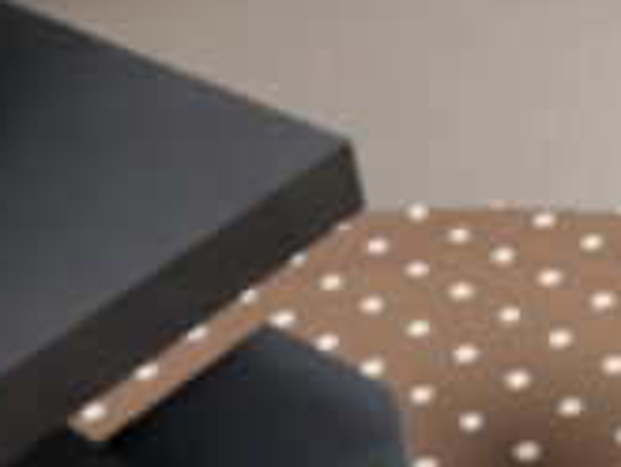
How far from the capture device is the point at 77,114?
11.4cm

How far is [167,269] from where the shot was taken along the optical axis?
3.80 inches

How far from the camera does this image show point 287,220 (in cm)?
10.2

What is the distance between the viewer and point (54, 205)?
0.105 m

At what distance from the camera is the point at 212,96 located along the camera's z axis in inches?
4.43
